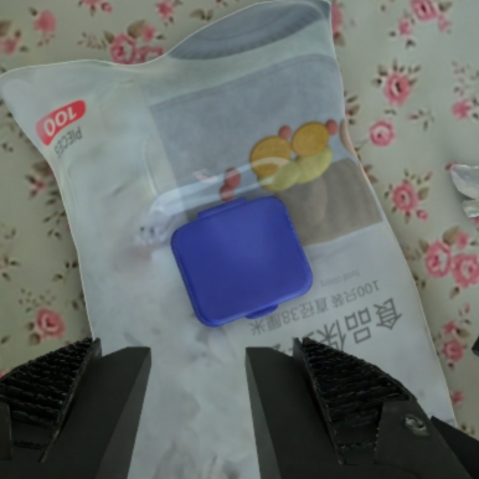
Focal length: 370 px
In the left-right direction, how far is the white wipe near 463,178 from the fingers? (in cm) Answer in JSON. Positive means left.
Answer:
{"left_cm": -17.0}
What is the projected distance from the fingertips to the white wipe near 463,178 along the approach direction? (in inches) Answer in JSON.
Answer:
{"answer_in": 4.8}
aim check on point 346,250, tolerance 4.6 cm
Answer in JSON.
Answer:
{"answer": false}
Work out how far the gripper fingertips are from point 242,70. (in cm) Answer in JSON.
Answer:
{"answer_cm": 15.6}
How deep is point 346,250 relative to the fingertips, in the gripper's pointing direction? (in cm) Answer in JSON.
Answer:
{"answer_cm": 9.6}
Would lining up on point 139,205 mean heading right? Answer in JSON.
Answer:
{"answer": false}
